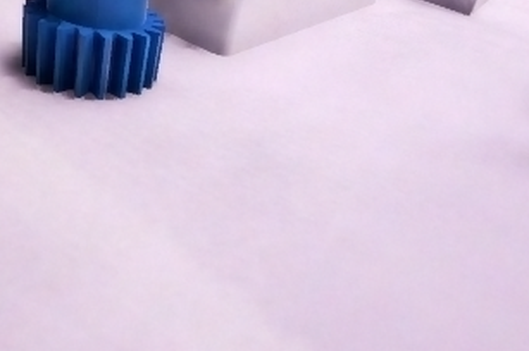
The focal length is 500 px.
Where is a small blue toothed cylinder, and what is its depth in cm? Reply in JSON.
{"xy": [109, 35], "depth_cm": 7.5}
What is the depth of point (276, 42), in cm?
12.3
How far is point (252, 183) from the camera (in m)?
0.069
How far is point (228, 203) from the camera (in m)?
0.063
